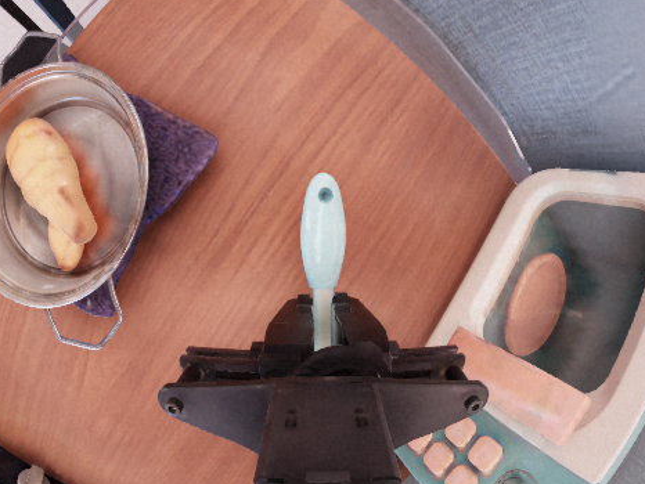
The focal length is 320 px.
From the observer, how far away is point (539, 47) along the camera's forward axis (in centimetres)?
14.9

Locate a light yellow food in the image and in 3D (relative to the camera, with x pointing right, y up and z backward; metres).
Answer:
[47,177], at (-0.113, 0.027, -0.096)

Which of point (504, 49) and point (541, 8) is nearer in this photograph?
point (541, 8)

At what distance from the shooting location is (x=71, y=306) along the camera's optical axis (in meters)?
0.134

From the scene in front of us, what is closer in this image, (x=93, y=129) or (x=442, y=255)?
(x=93, y=129)

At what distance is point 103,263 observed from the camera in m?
0.123

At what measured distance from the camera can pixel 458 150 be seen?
0.198 meters

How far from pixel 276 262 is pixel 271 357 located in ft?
0.257

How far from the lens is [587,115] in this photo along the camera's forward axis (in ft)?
0.506

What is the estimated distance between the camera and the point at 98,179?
120 millimetres

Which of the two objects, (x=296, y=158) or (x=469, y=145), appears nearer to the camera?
(x=296, y=158)

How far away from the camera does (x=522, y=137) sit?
0.733 ft

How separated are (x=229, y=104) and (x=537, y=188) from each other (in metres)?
0.211

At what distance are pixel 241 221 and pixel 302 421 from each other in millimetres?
115

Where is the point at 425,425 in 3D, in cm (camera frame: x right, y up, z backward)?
(3.2, -5.6, -8.3)

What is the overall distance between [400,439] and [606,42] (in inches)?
8.89

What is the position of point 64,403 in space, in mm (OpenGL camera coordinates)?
(-163, -102, -137)

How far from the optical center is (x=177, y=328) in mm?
157
